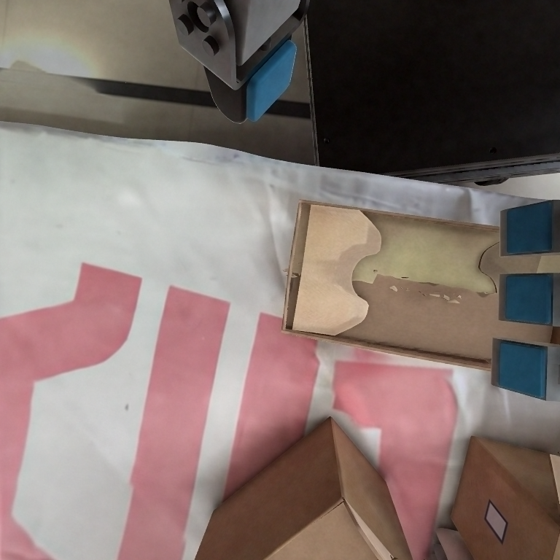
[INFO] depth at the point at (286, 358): 399 mm.
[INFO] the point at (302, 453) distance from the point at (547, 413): 301 mm.
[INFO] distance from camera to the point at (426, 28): 462 mm.
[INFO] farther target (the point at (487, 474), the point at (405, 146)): The point at (405, 146).
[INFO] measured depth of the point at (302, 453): 364 mm.
